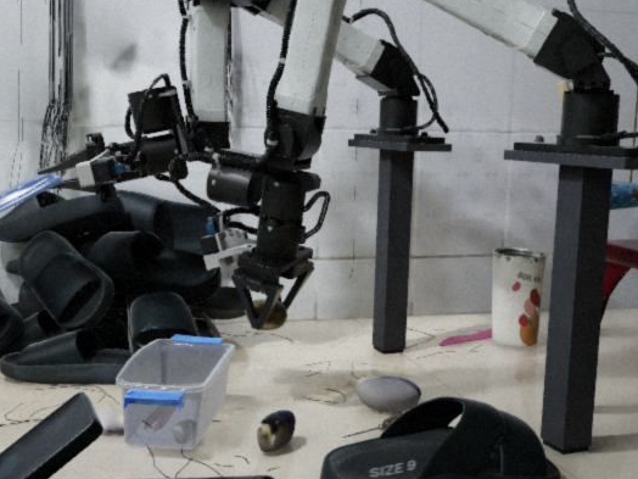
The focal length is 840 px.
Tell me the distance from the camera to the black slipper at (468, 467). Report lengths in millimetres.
Approximately 869 millimetres.
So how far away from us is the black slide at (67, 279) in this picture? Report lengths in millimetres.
Approximately 1291 millimetres.
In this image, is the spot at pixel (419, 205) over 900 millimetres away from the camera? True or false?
True.
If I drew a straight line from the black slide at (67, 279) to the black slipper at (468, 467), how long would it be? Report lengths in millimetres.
Approximately 707 millimetres.
